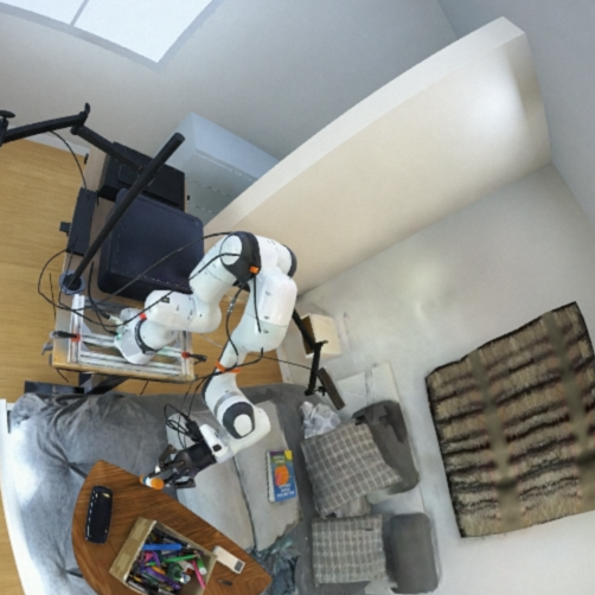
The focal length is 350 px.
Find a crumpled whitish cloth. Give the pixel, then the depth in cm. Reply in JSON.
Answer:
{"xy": [325, 418], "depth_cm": 214.3}

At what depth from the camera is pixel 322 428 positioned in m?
2.115

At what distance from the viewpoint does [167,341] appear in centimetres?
106.2

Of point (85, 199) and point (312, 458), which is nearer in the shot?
point (85, 199)

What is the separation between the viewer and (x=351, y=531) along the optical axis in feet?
5.785

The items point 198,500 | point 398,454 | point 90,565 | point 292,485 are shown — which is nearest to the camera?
point 90,565

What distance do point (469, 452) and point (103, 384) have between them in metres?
2.159

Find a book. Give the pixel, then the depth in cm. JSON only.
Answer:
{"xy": [287, 487], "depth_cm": 148.4}

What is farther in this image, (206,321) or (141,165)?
(206,321)

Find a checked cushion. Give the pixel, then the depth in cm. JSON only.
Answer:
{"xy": [351, 560], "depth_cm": 167.0}

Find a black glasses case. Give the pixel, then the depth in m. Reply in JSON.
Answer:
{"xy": [100, 532], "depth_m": 0.643}

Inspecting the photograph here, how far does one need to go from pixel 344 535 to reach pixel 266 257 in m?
1.806

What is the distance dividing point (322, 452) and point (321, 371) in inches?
38.59

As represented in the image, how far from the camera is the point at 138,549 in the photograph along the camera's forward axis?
2.101 ft

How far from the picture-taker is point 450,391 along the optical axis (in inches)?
83.39

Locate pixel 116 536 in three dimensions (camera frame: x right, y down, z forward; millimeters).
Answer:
(-475, 634, 691)

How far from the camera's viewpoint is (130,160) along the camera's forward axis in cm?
74.7

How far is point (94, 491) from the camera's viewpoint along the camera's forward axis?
2.276ft

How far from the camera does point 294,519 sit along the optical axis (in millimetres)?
1485

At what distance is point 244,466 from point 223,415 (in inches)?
29.78

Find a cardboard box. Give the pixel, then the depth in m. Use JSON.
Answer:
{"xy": [122, 571], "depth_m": 0.594}

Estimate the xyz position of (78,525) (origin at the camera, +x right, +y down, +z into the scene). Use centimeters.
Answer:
(-55.0, 57.5, 63.1)
